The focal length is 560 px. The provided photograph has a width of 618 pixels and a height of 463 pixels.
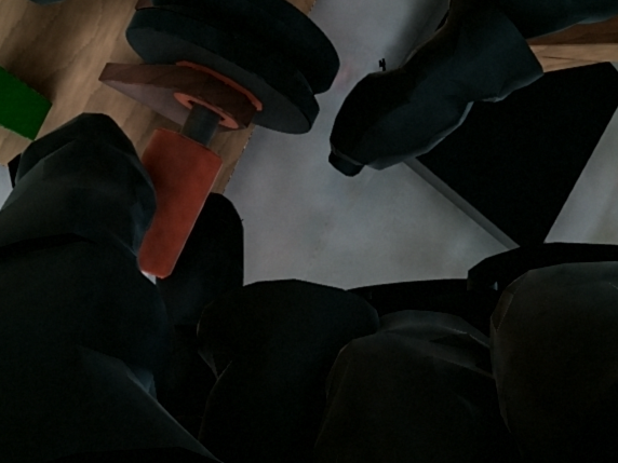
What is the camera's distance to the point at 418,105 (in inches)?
4.33

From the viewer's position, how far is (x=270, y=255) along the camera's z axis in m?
0.170

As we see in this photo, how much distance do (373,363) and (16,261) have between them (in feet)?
0.133

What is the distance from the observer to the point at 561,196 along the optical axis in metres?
0.202

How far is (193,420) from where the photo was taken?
108 mm

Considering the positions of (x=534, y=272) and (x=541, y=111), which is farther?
(x=541, y=111)

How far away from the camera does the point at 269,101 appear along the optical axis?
0.105 metres

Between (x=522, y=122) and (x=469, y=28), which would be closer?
(x=469, y=28)

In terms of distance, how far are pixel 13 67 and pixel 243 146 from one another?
0.187 feet

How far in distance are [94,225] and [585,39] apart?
12.6 cm

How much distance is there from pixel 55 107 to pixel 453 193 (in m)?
0.121

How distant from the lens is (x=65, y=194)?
68mm

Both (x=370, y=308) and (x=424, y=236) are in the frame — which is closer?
(x=370, y=308)

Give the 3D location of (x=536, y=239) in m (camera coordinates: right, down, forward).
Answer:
(0.080, 0.003, 0.199)

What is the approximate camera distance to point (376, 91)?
4.44 inches

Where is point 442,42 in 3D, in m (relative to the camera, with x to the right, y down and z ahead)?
(0.026, -0.037, 0.108)

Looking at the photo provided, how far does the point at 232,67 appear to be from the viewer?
94 millimetres
